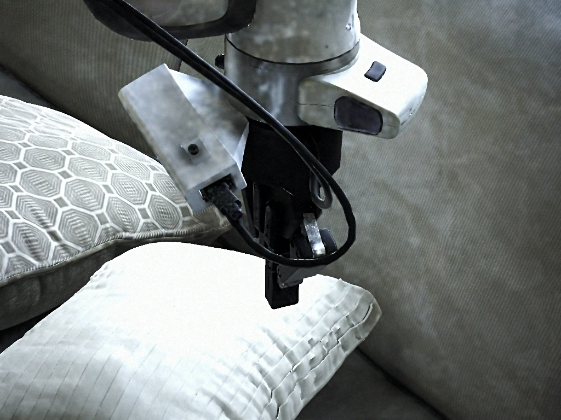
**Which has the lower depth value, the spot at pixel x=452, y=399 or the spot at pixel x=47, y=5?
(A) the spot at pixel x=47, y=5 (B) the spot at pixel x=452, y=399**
B

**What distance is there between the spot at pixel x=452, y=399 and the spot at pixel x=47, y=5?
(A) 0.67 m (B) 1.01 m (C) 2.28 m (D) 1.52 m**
B

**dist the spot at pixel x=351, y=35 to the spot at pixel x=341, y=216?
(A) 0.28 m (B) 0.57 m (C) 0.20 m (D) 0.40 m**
B

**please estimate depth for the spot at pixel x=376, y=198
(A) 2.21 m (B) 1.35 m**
B

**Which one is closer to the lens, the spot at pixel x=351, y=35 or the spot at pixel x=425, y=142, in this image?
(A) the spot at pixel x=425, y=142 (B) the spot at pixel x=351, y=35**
B

